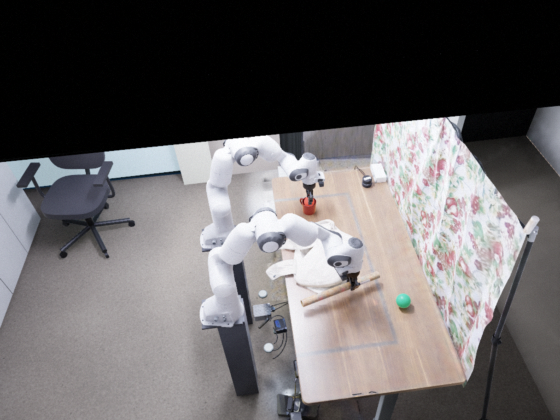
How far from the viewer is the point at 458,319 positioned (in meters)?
2.10

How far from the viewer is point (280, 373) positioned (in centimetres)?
301.2

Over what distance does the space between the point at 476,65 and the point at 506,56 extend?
0.07 m

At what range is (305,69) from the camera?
86.5 cm

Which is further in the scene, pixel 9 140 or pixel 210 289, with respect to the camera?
pixel 210 289

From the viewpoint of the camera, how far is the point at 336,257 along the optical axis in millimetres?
2104

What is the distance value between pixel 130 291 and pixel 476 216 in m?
2.65

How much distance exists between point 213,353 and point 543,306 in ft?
7.69

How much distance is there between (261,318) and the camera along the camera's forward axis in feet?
9.54

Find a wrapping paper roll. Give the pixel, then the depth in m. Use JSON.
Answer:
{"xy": [320, 297], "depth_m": 2.290}

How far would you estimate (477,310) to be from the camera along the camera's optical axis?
6.245 feet

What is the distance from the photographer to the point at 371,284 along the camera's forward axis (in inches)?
95.22

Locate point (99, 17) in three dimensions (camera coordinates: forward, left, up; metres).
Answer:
(1.083, 0.424, 0.453)

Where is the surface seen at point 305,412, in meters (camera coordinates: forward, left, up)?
(2.794, -0.154, -1.230)

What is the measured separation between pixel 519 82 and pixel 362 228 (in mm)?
1930

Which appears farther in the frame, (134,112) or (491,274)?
(491,274)

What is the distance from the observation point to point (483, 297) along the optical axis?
72.14 inches

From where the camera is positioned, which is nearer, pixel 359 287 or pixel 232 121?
pixel 232 121
